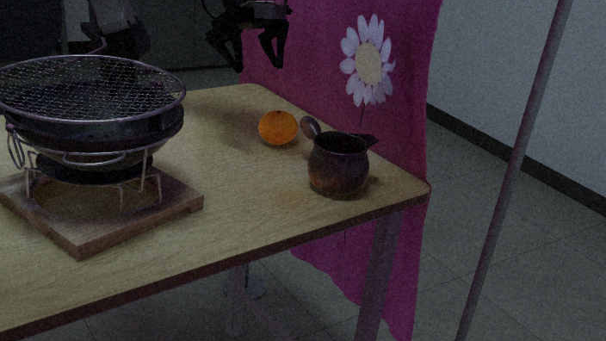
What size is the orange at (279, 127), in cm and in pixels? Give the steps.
Actual size ≈ 7.5 cm
Edge pixels: (258, 127), (297, 127)
Size in pixels = 297 − 258 = 39 px
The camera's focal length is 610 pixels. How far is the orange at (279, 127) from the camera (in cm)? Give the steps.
Distance from the camera = focal length × actual size ÷ size in pixels = 610 × 7.5 ÷ 39 = 117.3 cm
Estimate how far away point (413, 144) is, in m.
1.14
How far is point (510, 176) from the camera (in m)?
1.09
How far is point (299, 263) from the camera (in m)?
2.15
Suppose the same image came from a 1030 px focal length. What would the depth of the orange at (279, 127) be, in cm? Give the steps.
Distance from the camera = focal length × actual size ÷ size in pixels = 1030 × 7.5 ÷ 39 = 198.1 cm
